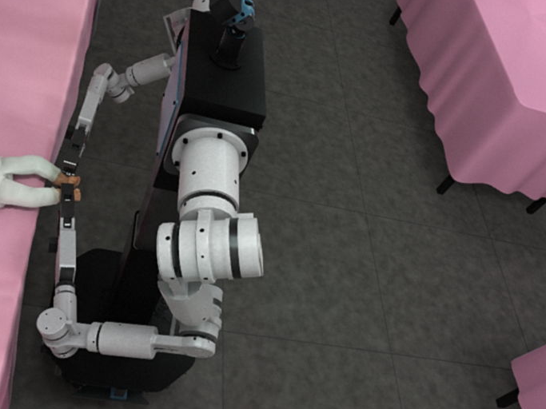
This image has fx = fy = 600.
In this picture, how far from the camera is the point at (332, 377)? Roughly 8 feet.
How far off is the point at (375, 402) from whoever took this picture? Close to 8 feet.
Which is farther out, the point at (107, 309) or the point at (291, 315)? I think the point at (291, 315).
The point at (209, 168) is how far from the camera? Its depth is about 4 feet.
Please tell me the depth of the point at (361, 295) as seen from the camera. Roughly 9 feet from the viewpoint.
